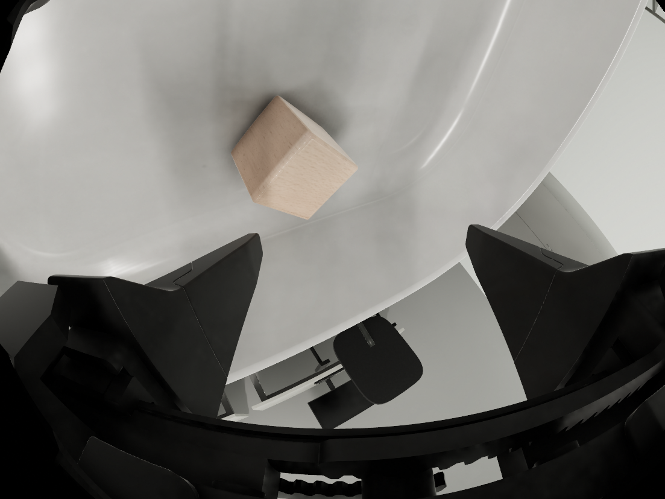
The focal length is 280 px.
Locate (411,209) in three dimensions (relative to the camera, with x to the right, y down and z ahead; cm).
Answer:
(7.4, -3.7, 25.0)

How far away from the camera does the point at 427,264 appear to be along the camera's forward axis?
0.24m

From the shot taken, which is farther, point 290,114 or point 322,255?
point 322,255

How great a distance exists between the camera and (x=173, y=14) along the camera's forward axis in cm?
7.3

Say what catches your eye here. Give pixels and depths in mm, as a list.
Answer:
- wooden cube (304, 178): 136 mm

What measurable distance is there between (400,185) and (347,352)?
1.59 meters

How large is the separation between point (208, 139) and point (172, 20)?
7.1 centimetres

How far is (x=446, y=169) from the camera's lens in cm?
24.5

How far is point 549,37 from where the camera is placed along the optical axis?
0.382ft

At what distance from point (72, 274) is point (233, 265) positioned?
0.16 metres

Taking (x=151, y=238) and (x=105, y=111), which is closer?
(x=105, y=111)

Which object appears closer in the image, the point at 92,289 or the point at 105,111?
the point at 92,289

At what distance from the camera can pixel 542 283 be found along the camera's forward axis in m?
0.06

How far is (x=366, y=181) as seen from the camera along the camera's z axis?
0.24m

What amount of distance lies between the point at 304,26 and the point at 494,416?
16.5 centimetres

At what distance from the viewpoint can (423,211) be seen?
250 millimetres

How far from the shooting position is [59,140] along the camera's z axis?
3.16 inches

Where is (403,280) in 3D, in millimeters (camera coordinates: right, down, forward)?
(60, 27, 229)
